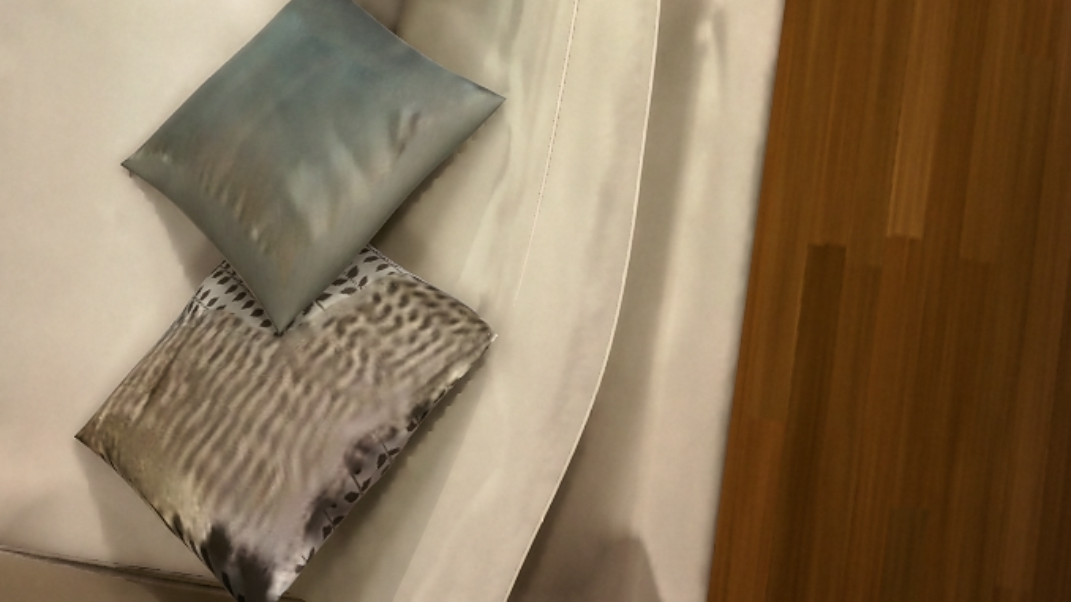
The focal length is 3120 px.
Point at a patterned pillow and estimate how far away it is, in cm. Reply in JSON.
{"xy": [360, 383], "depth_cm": 344.0}
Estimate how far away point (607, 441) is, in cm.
357.9
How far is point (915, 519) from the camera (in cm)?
442.7
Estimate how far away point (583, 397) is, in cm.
345.2
